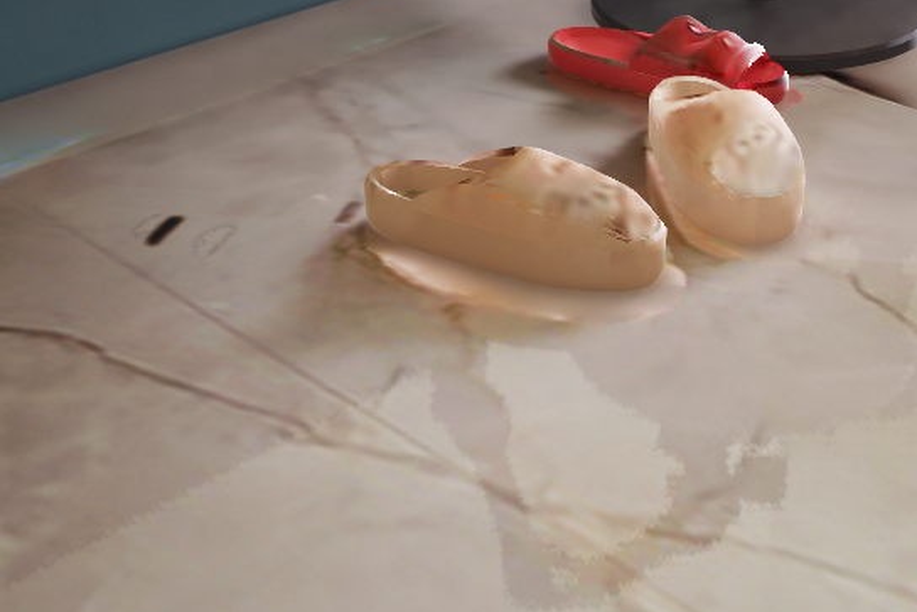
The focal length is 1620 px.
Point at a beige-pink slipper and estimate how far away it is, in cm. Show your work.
Pixel: (518, 226)
Endpoints: (499, 274), (535, 148)
Span in pixels = √((535 − 499)² + (274 − 148)²) = 131 px
Real span ≈ 9.8 cm
Distance from the camera = focal length × real span ÷ span in pixels = 1620 × 9.8 ÷ 131 = 121.2 cm
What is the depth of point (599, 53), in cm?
154.6
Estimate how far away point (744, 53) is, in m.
1.48
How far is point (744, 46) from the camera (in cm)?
149.4
